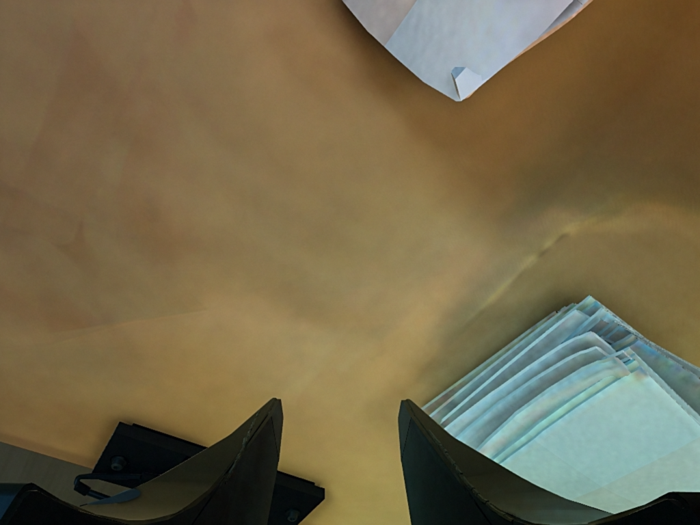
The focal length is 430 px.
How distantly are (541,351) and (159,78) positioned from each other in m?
0.31

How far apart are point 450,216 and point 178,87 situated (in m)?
0.18

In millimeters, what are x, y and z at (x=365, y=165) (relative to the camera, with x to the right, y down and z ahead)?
(10, -61, 269)

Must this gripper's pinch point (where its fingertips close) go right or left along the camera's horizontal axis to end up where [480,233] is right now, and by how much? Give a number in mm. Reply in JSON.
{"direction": "right", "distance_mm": 93}

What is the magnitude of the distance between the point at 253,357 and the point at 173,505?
0.29m

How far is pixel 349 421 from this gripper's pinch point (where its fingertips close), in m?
0.28

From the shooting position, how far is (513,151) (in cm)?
26.9

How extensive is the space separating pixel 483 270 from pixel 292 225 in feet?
0.46

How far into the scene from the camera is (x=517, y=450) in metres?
0.30

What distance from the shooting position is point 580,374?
0.879 ft

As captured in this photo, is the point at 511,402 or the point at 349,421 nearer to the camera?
the point at 511,402

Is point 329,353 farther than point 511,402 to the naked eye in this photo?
Yes

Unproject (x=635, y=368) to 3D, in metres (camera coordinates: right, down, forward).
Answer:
(0.169, 0.063, 0.256)

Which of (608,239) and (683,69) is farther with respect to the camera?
(608,239)

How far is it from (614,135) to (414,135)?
0.407 ft

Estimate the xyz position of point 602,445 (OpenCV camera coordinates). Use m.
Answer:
(0.166, 0.120, 0.284)

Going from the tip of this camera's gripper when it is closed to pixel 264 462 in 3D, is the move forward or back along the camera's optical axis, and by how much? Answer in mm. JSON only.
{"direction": "back", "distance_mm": 25}

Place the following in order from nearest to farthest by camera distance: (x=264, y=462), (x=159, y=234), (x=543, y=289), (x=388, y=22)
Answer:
(x=264, y=462), (x=388, y=22), (x=159, y=234), (x=543, y=289)

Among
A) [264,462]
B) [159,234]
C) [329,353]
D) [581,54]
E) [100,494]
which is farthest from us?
[100,494]

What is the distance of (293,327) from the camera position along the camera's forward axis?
335 mm

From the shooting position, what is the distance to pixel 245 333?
0.34 metres

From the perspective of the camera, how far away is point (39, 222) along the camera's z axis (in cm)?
28.1

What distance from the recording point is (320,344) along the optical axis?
0.34 meters

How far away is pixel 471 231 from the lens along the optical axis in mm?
297

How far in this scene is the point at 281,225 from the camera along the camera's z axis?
0.949ft

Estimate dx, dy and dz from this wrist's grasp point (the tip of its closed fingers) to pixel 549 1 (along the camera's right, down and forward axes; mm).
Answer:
(84, -148, 37)
